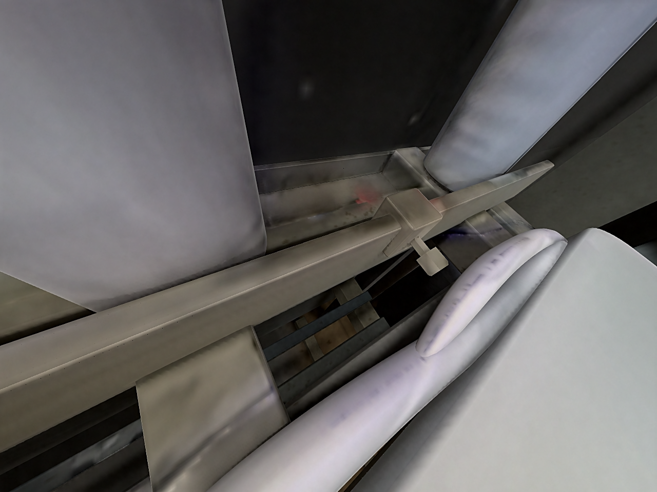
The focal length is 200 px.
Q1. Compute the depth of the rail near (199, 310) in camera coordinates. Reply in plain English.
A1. Close to 4.9 cm.

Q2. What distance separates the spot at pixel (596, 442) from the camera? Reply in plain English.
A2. About 7.1 cm.

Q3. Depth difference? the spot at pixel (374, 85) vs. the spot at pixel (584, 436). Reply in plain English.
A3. Depth difference is 7.7 cm.

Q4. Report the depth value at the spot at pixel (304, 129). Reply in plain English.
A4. Roughly 14.7 cm from the viewpoint.

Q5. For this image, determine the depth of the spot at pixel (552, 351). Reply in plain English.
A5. Roughly 8.7 cm.

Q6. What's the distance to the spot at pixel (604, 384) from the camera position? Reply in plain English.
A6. Its depth is about 8.5 cm.

